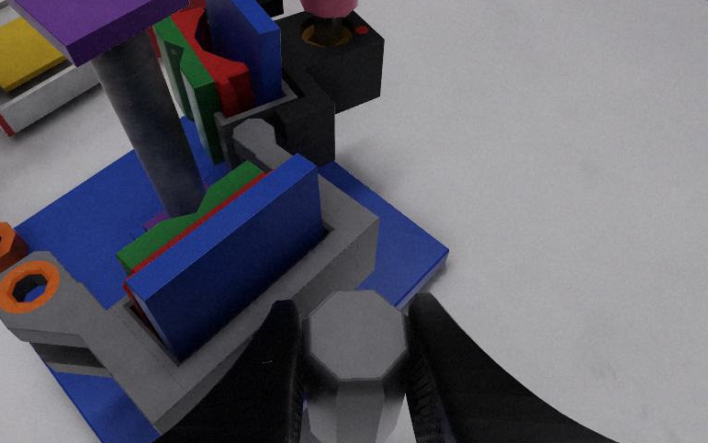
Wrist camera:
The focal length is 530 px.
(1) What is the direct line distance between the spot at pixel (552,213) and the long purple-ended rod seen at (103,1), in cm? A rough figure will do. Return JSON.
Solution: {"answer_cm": 21}
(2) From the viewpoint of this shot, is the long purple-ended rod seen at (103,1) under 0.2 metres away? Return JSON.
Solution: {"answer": true}
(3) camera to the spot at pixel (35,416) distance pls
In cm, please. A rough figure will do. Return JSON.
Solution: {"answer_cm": 20}
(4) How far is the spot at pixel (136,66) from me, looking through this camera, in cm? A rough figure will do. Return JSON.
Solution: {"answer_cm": 13}
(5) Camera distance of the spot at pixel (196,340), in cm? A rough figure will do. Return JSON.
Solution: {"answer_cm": 13}
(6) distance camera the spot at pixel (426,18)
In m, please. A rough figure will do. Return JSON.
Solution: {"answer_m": 0.33}
